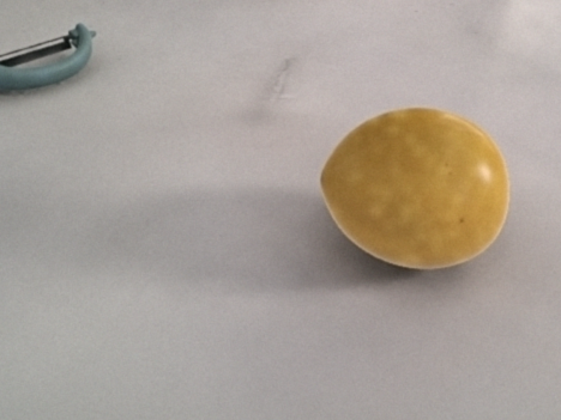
In this picture, how far from the camera is the yellow lemon @ (434, 202)?

approx. 168 mm

In this picture, how far from the camera is pixel (109, 61)?

approx. 350 mm

In this picture, how far from the camera is pixel (277, 189)?

approx. 243 mm

In this picture, how far from the camera is pixel (106, 14)?

approx. 415 mm

In this picture, how far from the camera is pixel (333, 87)?

approx. 317 mm

In this picture, how far from the camera is pixel (446, 293)?

approx. 194 mm

What distance is there between the yellow lemon @ (434, 202) and pixel (106, 14)?

approx. 340 mm

